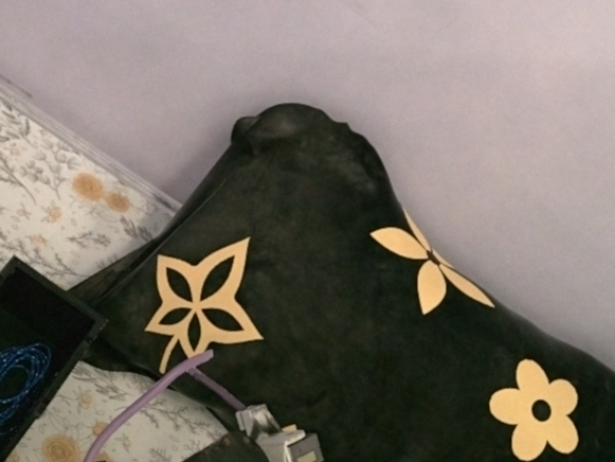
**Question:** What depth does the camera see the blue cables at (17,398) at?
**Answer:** 1.17 meters.

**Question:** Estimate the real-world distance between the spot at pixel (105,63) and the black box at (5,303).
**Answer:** 0.32 meters.

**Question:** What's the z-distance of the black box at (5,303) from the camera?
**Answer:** 1.23 meters.

